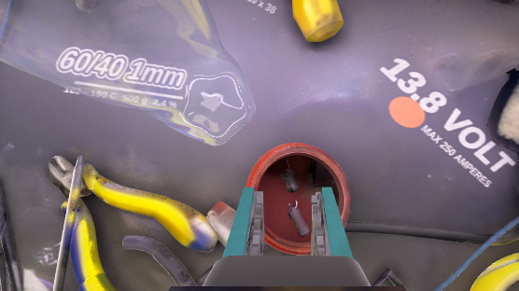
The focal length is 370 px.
Gripper needs to face the small resistor at 299,223. What's the shift across and up/down? A rough figure will do.
0.01 m right; 0.04 m down.
Gripper needs to face the yellow tape roll at 514,264. What's the shift across and up/down? A rough figure will do.
0.13 m right; 0.07 m down.
Gripper needs to face the thin black tweezers at 0,227. What's the shift across and up/down? A rough figure will do.
0.18 m left; 0.06 m down.
is it lined up with the grey resistor at 291,181 within 0.045 m or not
Yes.
What left-right shift would put the TCP in line with the point at 167,178? A rough figure will do.
0.08 m left.
gripper pushed 0.1 m where it points... still short of the grey resistor at 291,181?
No.
